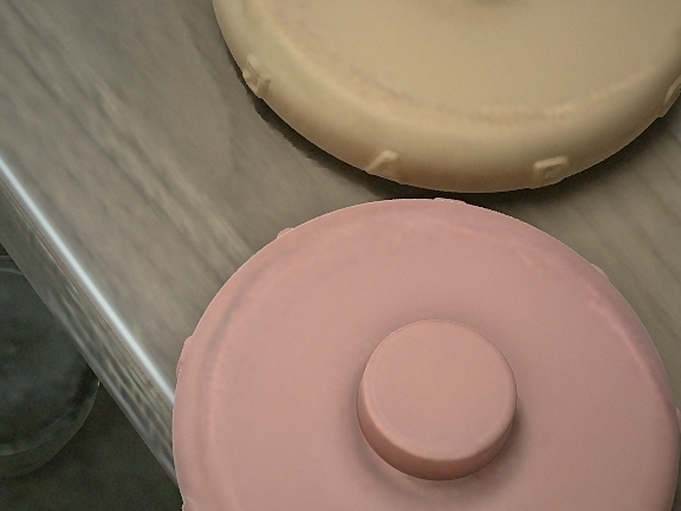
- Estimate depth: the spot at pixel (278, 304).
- about 38.9 cm
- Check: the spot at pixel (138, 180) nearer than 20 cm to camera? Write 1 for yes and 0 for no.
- 0
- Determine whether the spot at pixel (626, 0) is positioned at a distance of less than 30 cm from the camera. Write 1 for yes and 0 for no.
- 0
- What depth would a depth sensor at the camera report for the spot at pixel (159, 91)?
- about 42.6 cm
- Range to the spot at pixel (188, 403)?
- about 38.1 cm
